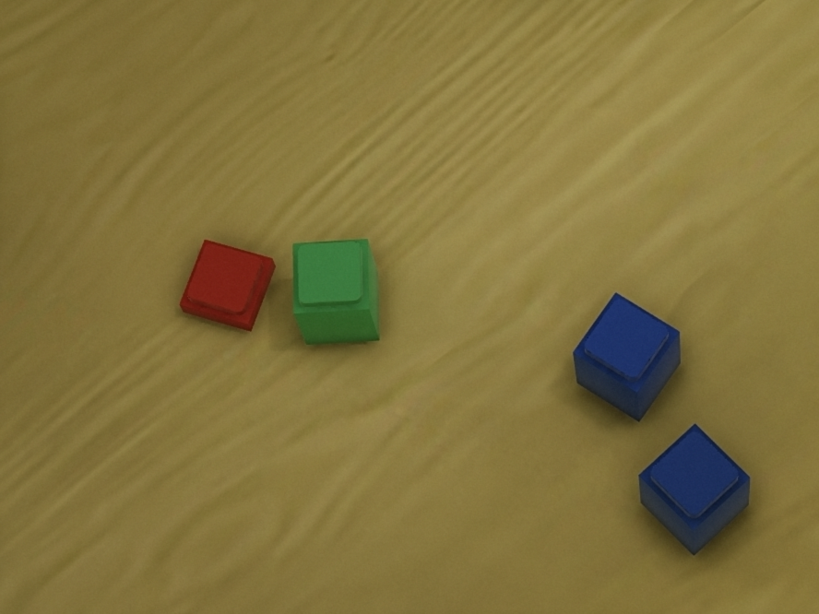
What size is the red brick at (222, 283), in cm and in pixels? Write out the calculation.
Physical size ≈ 3.3 cm
Endpoints: (191, 274), (264, 295)
Apparent size = √((264 - 191)² + (295 - 274)²) = 76 px
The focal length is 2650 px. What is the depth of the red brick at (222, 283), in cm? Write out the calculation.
Distance from the camera = focal length × physical size / apparent size = 2650 × 3.3 / 76 = 115.1 cm
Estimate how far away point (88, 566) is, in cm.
111.7
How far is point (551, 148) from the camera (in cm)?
117.1
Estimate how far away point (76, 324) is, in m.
1.158
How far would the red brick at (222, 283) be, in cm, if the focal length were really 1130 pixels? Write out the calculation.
Distance from the camera = focal length × physical size / apparent size = 1130 × 3.3 / 76 = 49.1 cm
